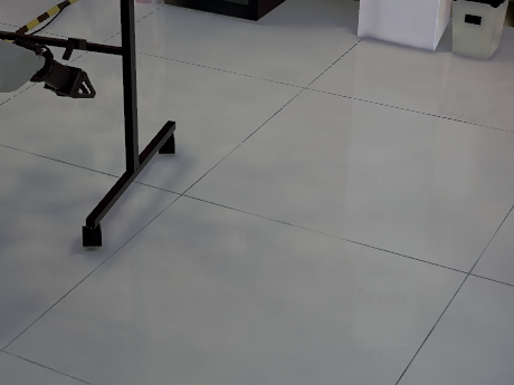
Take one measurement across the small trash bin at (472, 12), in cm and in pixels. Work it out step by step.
True span ≈ 17.6 cm
Edges: (452, 12), (503, 21)
Span in pixels = √((503 − 452)² + (21 − 12)²) = 52 px
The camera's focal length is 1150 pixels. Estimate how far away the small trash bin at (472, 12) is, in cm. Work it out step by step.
Distance = focal length × true span / span in pixels = 1150 × 17.6 / 52 = 389.2 cm
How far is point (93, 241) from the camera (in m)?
2.890
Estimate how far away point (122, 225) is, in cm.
301.0
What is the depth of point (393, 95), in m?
3.668
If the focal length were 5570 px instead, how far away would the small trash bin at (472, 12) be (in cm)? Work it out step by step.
Distance = focal length × true span / span in pixels = 5570 × 17.6 / 52 = 1885.2 cm
